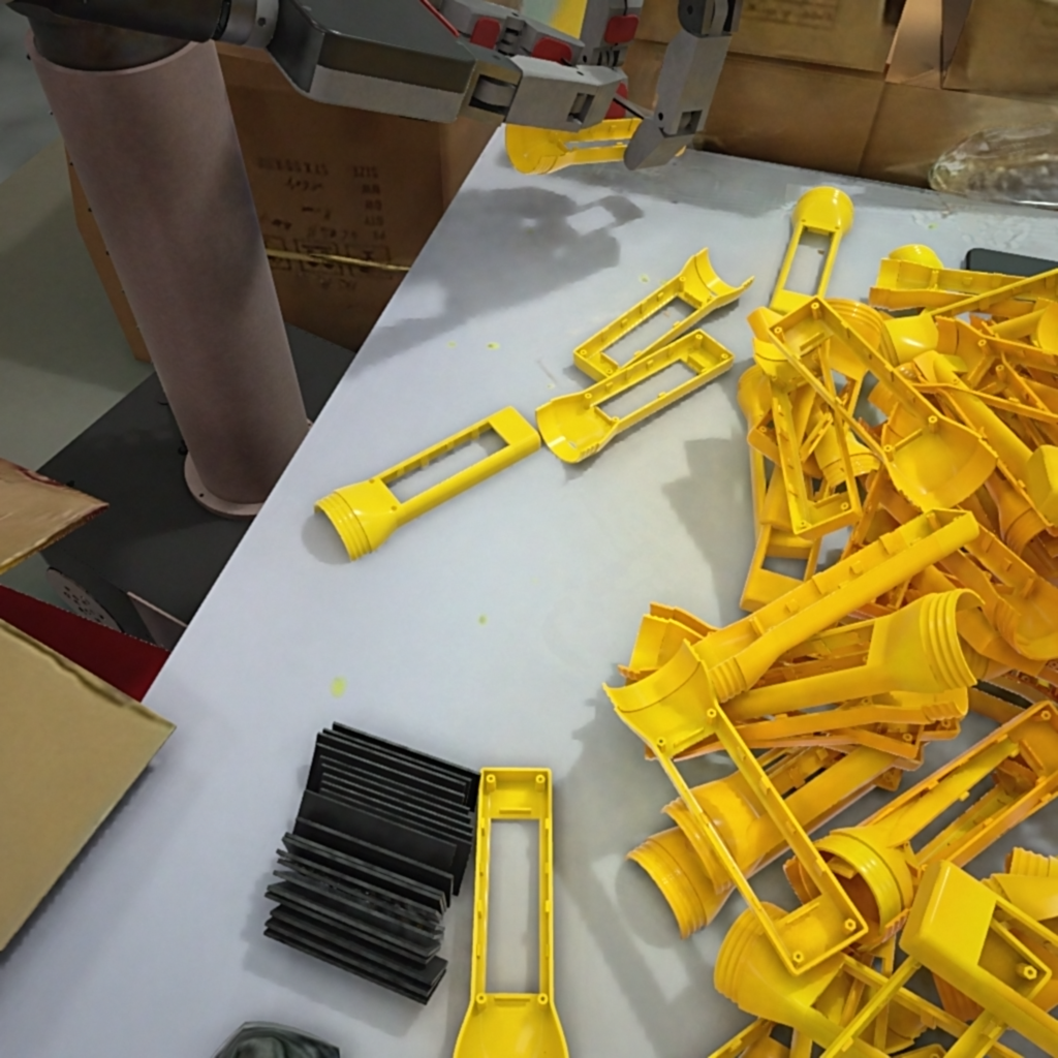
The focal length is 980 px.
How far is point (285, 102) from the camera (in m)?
1.35
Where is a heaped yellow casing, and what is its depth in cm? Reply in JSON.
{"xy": [944, 938], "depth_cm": 37.7}
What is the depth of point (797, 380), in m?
0.65
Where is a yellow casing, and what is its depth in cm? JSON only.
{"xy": [358, 507], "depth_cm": 64.8}
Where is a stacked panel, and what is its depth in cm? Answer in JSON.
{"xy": [423, 774], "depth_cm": 54.1}
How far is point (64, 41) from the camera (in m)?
0.81
